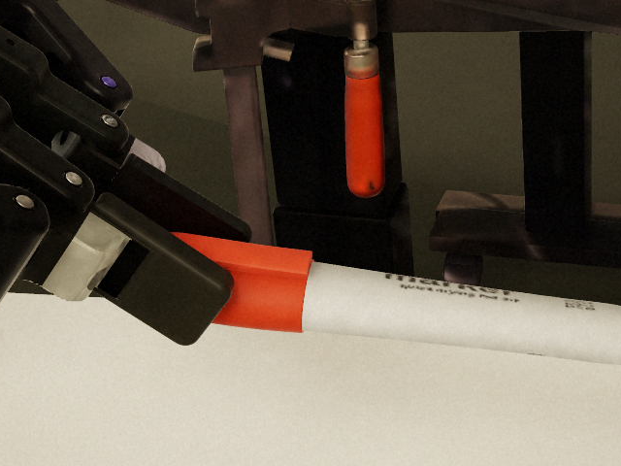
For the spot at pixel (540,265) and the spot at pixel (453,120), whose distance to the camera is larger? Answer: the spot at pixel (453,120)
Does the spot at pixel (194,376) sit beyond the 40in mark from the camera? Write 1 for yes and 0 for no. Answer: 0
Can you tell how far the spot at pixel (453,349) is from the camera? Answer: about 22.1in
Which is the more faraway one, the spot at pixel (466,125) or the spot at pixel (401,328)? Answer: the spot at pixel (466,125)
How far into the scene is the spot at pixel (110,311), counting from the camera? Answer: about 24.1in
